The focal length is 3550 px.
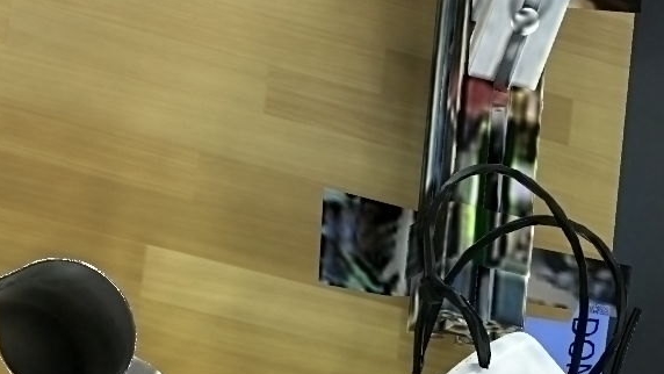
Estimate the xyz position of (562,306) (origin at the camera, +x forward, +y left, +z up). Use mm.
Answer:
(1784, -116, -60)

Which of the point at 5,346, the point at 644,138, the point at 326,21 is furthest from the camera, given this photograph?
the point at 644,138

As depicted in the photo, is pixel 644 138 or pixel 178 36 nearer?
pixel 178 36

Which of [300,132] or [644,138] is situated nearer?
[300,132]

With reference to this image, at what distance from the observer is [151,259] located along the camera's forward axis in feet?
5.591

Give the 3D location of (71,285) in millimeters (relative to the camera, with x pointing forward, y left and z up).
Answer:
(1622, 119, -45)

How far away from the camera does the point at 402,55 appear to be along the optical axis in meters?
1.792

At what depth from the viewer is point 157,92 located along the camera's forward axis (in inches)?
68.20

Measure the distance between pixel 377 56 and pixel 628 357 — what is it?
0.929 meters

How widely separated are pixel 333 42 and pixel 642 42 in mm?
1013

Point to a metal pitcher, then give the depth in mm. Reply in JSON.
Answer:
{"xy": [45, 316], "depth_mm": 1666}

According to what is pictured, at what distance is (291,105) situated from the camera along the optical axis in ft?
5.771

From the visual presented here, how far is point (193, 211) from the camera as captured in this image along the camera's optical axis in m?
1.720

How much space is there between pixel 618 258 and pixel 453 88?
0.955 m

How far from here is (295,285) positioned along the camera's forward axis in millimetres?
1730

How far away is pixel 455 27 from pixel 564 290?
5.66 inches

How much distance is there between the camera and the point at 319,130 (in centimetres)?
176.1

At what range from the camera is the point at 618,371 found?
2.657 metres
